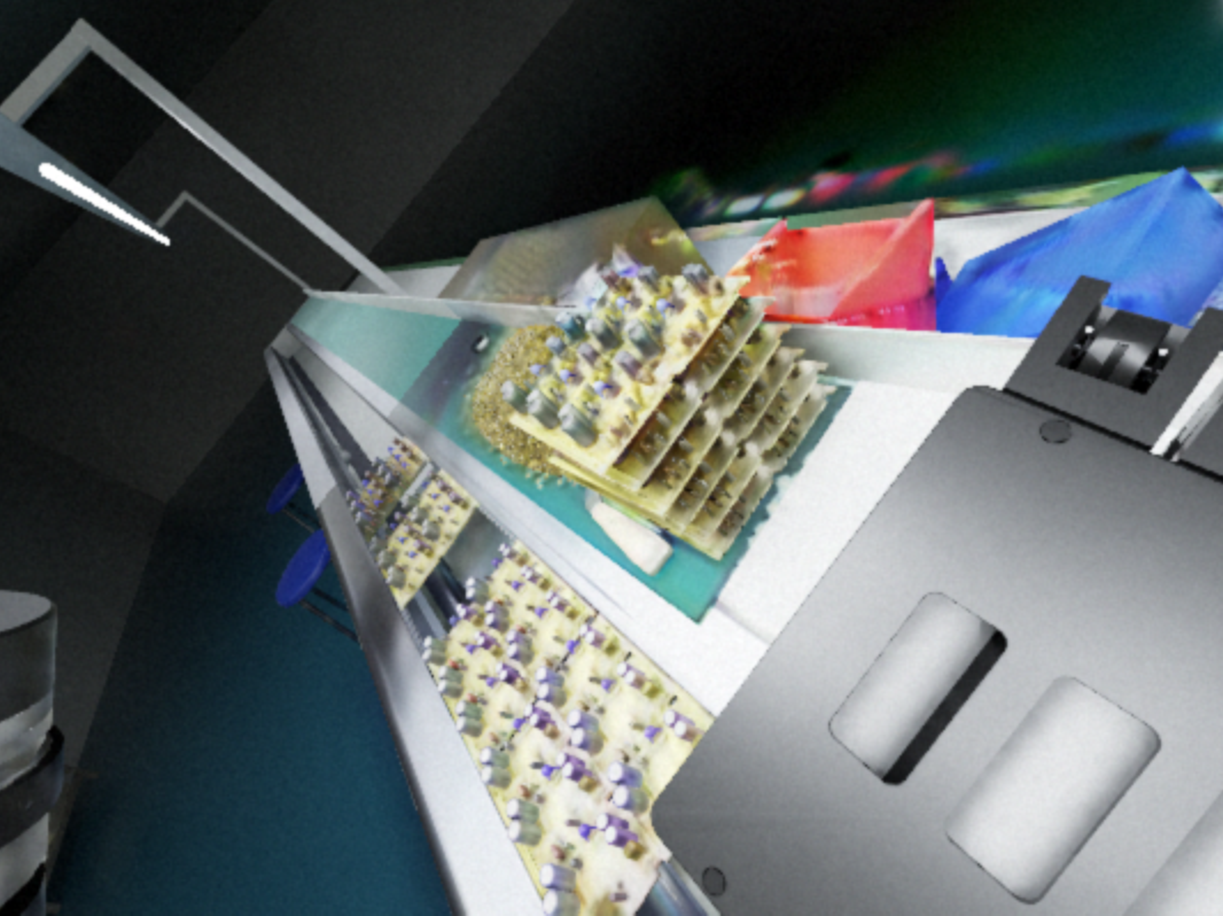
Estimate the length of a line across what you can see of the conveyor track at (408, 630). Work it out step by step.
True span ≈ 9.2 cm
Endpoints: (363, 647), (438, 620)
Apparent span = √((438 - 363)² + (647 - 620)²) = 80 px
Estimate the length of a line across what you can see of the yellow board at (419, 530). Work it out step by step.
True span ≈ 14.1 cm
Endpoints: (385, 576), (456, 482)
Apparent span = √((456 - 385)² + (576 - 482)²) = 118 px
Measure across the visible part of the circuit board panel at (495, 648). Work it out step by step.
True span ≈ 14.4 cm
Endpoints: (451, 711), (552, 570)
Apparent span = √((552 - 451)² + (711 - 570)²) = 173 px
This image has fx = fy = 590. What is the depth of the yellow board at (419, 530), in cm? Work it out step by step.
Depth = focal length · true span / apparent span = 590 · 14.1 / 118 = 70.5 cm
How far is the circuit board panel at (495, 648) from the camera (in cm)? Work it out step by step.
Depth = focal length · true span / apparent span = 590 · 14.4 / 173 = 49.1 cm
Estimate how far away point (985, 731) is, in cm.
11.5
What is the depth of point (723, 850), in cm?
13.1
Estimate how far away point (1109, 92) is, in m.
1.464
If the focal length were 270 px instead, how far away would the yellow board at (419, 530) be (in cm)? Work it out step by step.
Depth = focal length · true span / apparent span = 270 · 14.1 / 118 = 32.3 cm
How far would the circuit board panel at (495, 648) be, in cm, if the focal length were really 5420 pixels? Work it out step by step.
Depth = focal length · true span / apparent span = 5420 · 14.4 / 173 = 451.1 cm
